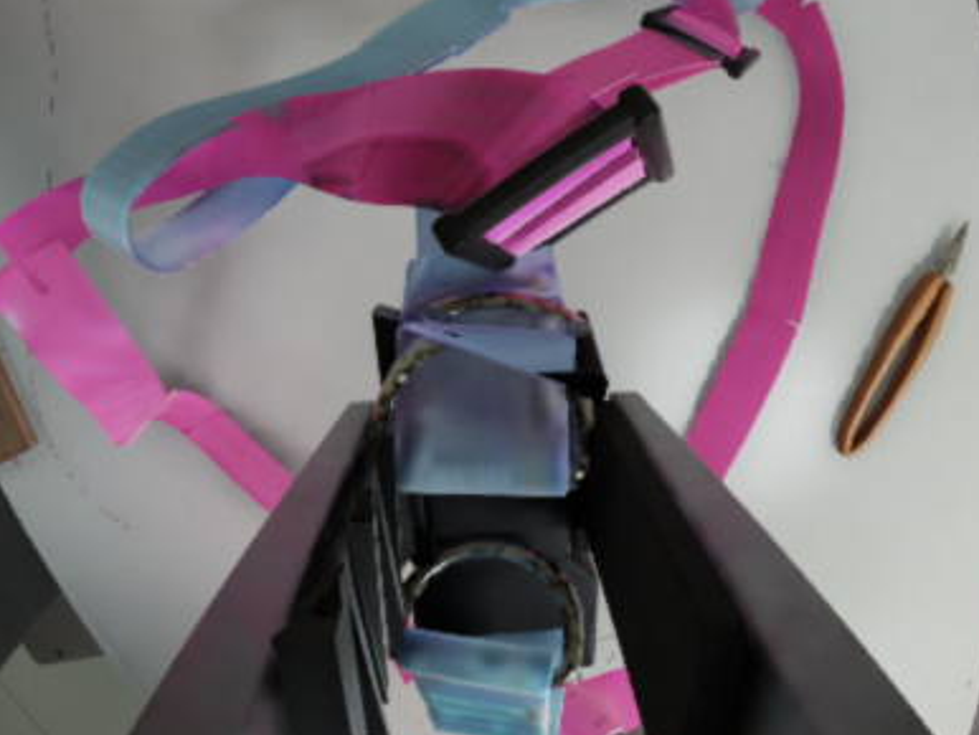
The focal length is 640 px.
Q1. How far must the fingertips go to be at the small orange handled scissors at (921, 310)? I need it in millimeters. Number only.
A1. 198

